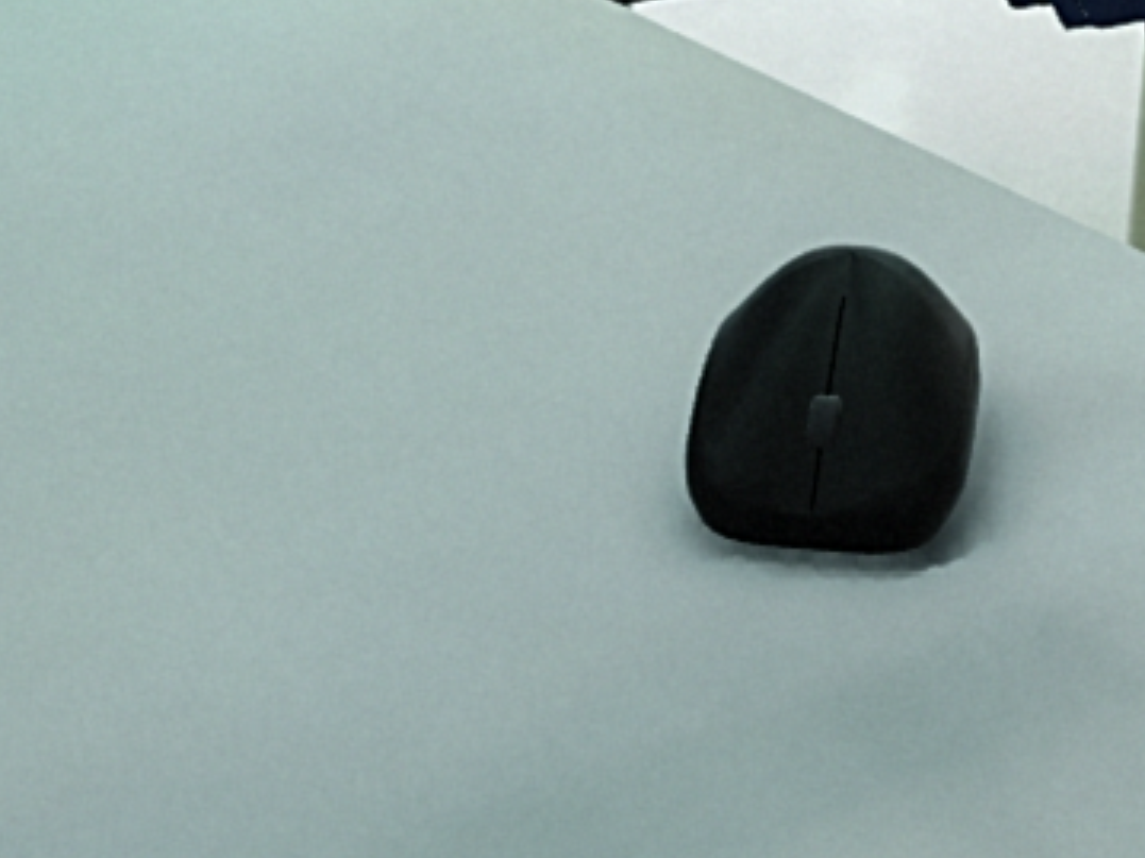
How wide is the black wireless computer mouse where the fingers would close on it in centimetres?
5.5 cm
